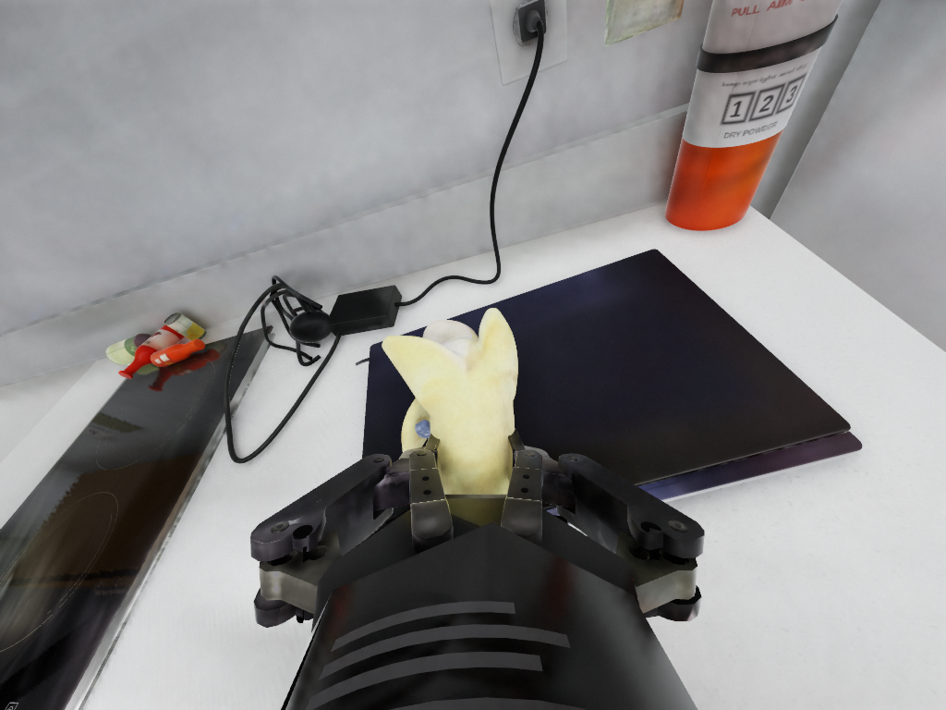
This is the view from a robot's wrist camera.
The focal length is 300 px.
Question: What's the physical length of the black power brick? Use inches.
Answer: 3.7 inches.

